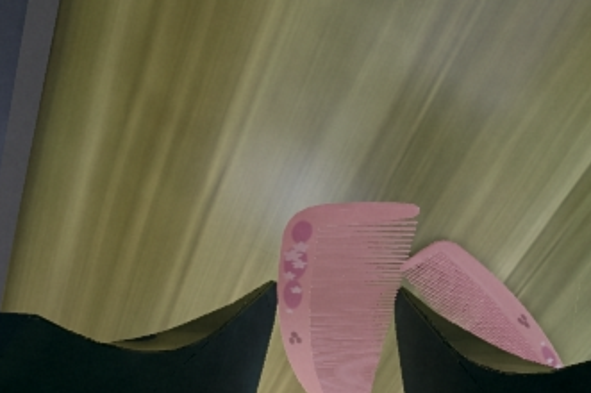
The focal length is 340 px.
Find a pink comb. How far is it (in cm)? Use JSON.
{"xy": [338, 351], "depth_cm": 19.0}
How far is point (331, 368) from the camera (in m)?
0.209
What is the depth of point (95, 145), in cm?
24.0
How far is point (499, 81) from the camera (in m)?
0.221
